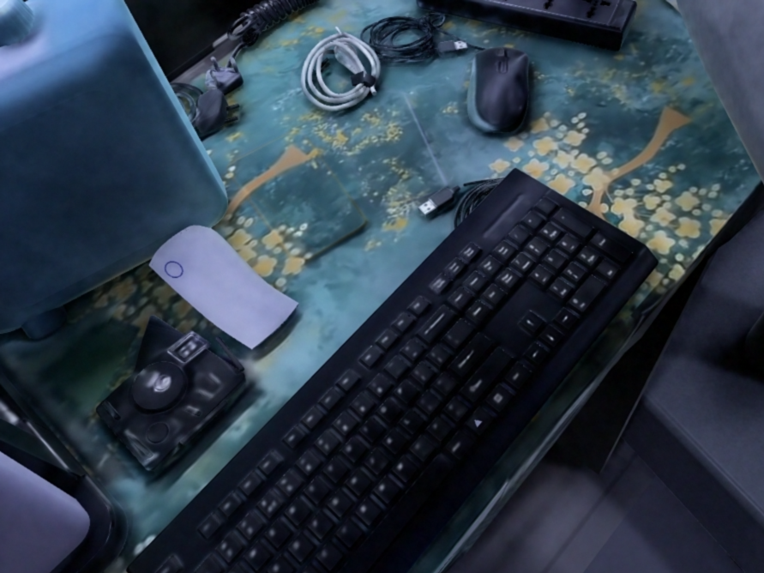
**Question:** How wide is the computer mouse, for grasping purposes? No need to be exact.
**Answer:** 6 cm

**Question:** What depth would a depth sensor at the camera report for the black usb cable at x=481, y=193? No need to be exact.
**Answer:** 59 cm

